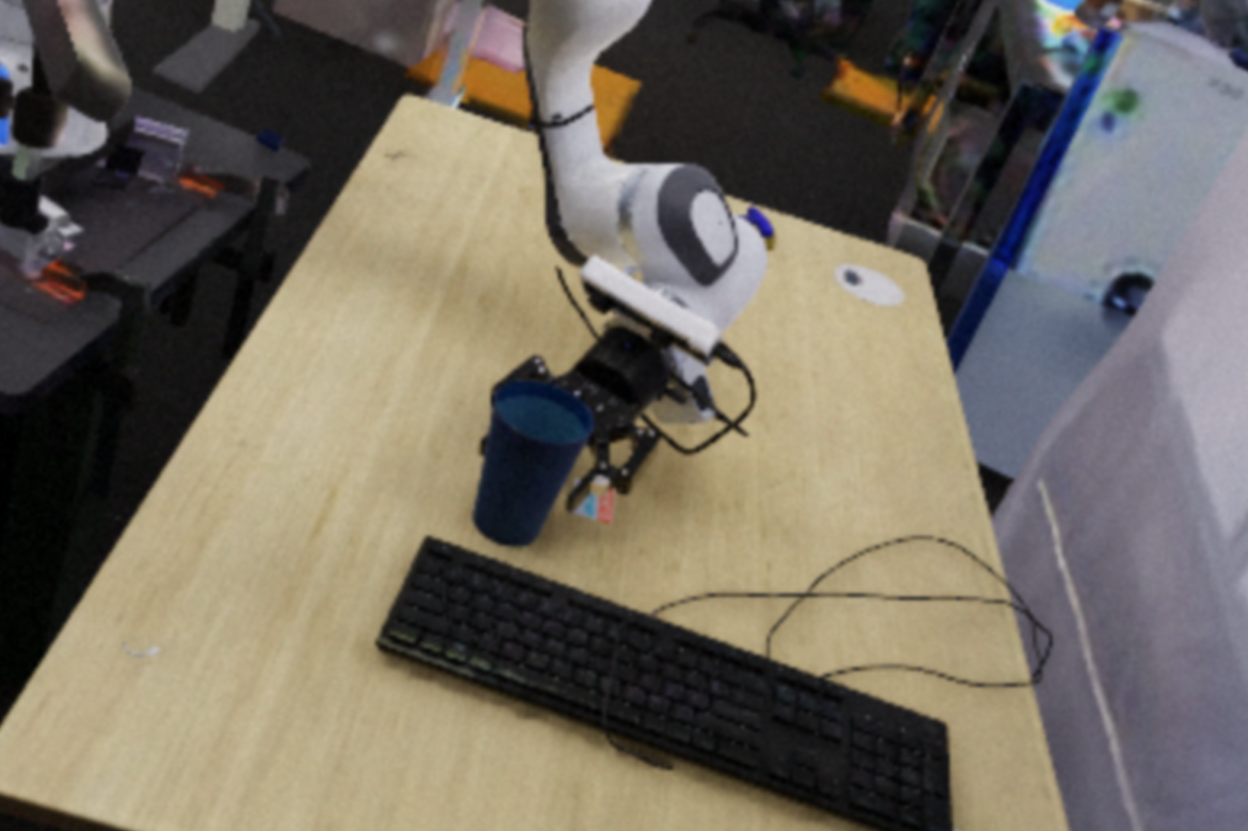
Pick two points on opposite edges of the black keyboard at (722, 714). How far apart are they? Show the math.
Real size ≈ 44.1 cm
Edge pixels: (397, 596), (952, 799)
Apparent size = √((952 − 397)² + (799 − 596)²) = 591 px
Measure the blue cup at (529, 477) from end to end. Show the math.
Real size ≈ 13.8 cm
Edge pixels: (516, 548), (548, 385)
Apparent size = √((548 − 516)² + (548 − 385)²) = 166 px
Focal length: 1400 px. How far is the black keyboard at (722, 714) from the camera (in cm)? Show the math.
Distance from the camera = focal length × real size / apparent size = 1400 × 44.1 / 591 = 104.5 cm
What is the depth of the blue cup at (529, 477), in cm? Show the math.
Distance from the camera = focal length × real size / apparent size = 1400 × 13.8 / 166 = 116.4 cm
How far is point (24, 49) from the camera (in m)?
1.266
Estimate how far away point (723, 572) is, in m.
1.228
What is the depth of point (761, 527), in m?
1.302
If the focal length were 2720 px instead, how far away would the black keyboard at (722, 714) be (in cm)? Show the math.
Distance from the camera = focal length × real size / apparent size = 2720 × 44.1 / 591 = 203.0 cm
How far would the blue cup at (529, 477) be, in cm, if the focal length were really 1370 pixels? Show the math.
Distance from the camera = focal length × real size / apparent size = 1370 × 13.8 / 166 = 113.9 cm
